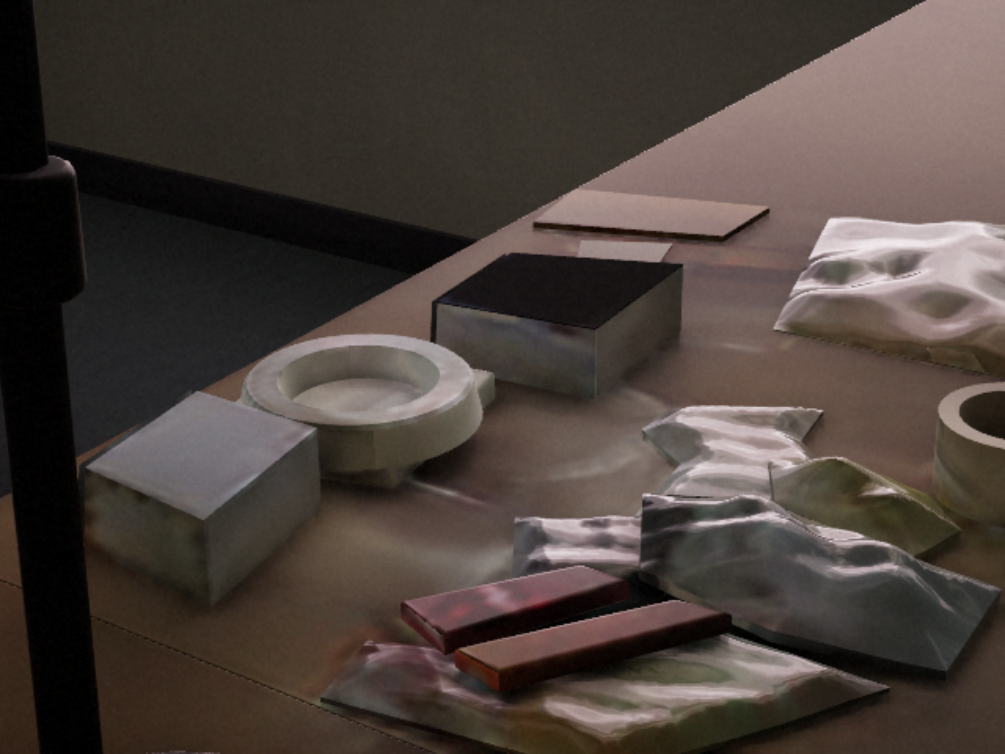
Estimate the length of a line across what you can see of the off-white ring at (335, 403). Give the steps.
Real size ≈ 11.3 cm
Endpoints: (242, 389), (480, 425)
Size in pixels = √((480 − 242)² + (425 − 389)²) = 241 px
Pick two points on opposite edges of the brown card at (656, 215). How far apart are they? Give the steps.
Real size ≈ 12.5 cm
Endpoints: (551, 208), (751, 223)
Size in pixels = √((751 − 551)² + (223 − 208)²) = 201 px
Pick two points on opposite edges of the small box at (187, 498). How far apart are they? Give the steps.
Real size ≈ 9.7 cm
Endpoints: (115, 562), (280, 416)
Size in pixels = √((280 − 115)² + (562 − 416)²) = 220 px
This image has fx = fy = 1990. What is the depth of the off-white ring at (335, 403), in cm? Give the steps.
Depth = focal length × real size / size in pixels = 1990 × 11.3 / 241 = 93.3 cm
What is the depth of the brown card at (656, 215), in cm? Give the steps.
Depth = focal length × real size / size in pixels = 1990 × 12.5 / 201 = 123.8 cm
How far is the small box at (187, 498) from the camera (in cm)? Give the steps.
Depth = focal length × real size / size in pixels = 1990 × 9.7 / 220 = 87.7 cm
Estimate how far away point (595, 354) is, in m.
0.98
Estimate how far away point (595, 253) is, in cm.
117.3
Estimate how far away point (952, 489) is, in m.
0.88
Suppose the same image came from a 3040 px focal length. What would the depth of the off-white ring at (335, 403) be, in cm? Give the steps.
Depth = focal length × real size / size in pixels = 3040 × 11.3 / 241 = 142.5 cm
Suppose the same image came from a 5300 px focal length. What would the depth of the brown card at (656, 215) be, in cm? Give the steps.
Depth = focal length × real size / size in pixels = 5300 × 12.5 / 201 = 329.6 cm
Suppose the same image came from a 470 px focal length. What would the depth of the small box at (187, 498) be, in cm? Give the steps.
Depth = focal length × real size / size in pixels = 470 × 9.7 / 220 = 20.7 cm
